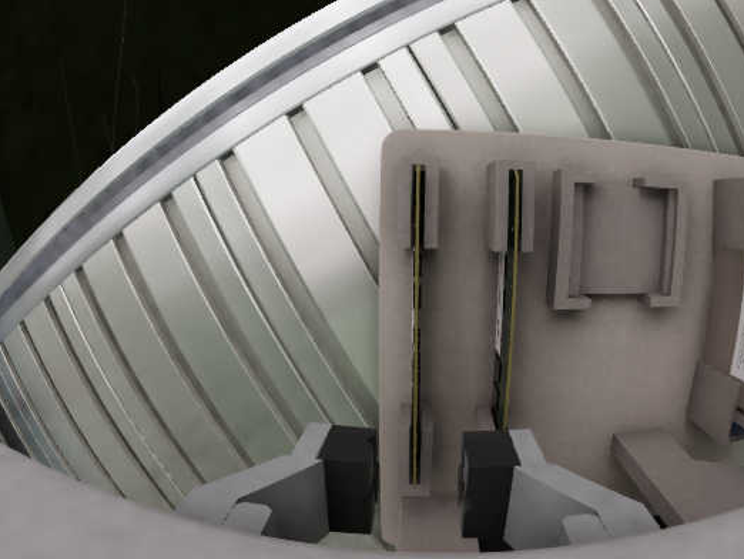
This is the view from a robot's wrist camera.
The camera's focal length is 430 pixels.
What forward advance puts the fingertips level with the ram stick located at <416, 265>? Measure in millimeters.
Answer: The ram stick located at <416, 265> is 68 mm ahead.
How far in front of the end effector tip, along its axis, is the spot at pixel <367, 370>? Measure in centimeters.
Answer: 10.6 cm or so.
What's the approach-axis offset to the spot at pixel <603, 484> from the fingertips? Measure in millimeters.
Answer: It's 103 mm.
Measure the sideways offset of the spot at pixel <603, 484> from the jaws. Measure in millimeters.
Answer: Best guess: 98 mm to the right.
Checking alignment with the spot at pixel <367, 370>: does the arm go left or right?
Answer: Hmm, left.
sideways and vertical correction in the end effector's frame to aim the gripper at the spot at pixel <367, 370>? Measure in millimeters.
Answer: The alignment correction needed for the spot at pixel <367, 370> in the tool frame is 26 mm to the left and 19 mm down.
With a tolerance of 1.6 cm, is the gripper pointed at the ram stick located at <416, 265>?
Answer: No
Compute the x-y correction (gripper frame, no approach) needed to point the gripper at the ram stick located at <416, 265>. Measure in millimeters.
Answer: Aligning the claw with the ram stick located at <416, 265> in the gripper frame takes 2 mm to the left and 35 mm up.
